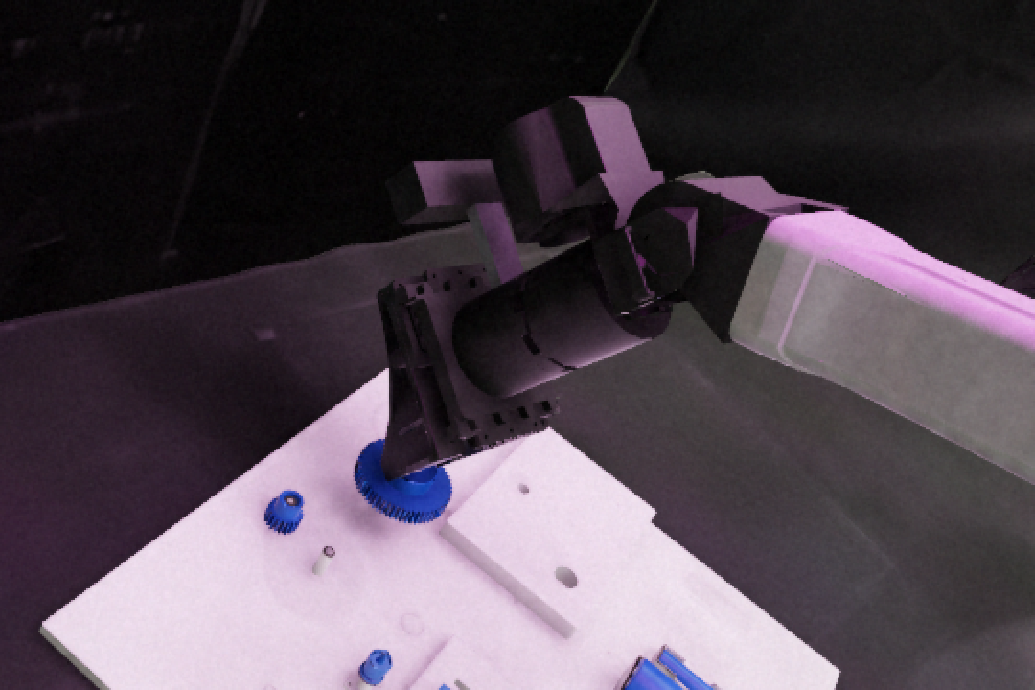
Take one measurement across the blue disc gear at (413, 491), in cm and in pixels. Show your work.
Actual size ≈ 6.1 cm
Endpoints: (354, 464), (446, 506)
Size in pixels = √((446 − 354)² + (506 − 464)²) = 101 px
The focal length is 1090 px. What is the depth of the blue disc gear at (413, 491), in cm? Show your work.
Distance from the camera = focal length × actual size ÷ size in pixels = 1090 × 6.1 ÷ 101 = 65.8 cm
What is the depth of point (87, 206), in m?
1.34
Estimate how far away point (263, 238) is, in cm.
166.7
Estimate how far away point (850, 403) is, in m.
1.08
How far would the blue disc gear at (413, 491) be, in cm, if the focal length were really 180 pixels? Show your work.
Distance from the camera = focal length × actual size ÷ size in pixels = 180 × 6.1 ÷ 101 = 10.9 cm
